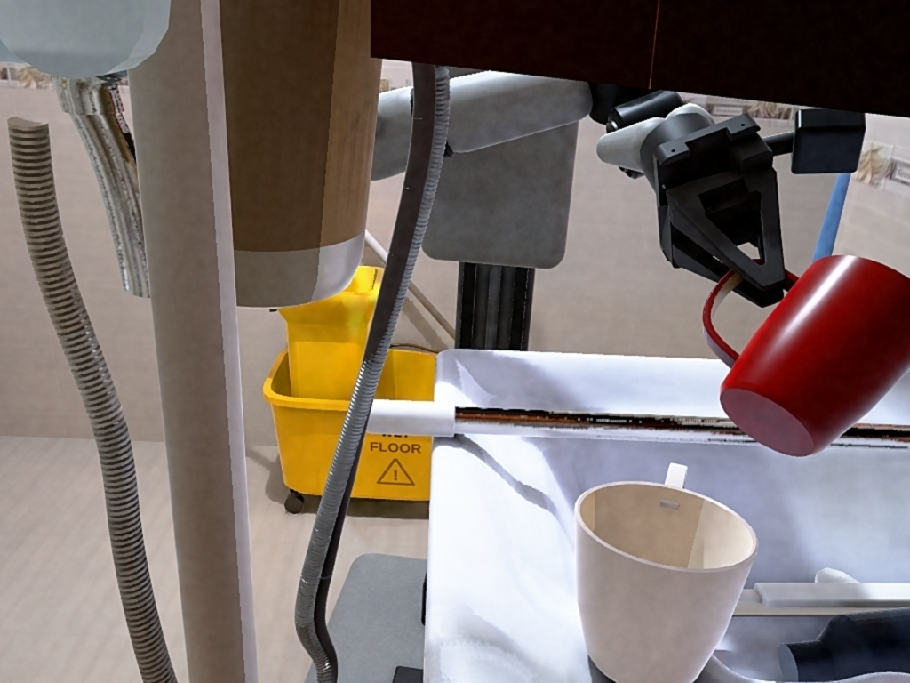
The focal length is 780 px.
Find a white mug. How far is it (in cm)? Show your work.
Location: (659, 630)
Opposite edges: (575, 574), (749, 572)
Size in pixels = √((749 − 575)² + (574 − 572)²) = 174 px
True size ≈ 7.9 cm
Distance from the camera = focal length × true size / size in pixels = 780 × 7.9 / 174 = 35.4 cm
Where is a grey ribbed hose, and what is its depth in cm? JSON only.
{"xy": [317, 542], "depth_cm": 45.1}
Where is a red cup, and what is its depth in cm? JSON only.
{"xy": [861, 346], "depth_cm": 40.4}
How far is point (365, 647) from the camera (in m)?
1.208
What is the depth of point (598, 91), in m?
0.621
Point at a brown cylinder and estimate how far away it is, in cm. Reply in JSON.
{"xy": [252, 271], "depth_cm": 25.3}
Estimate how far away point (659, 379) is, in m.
0.696
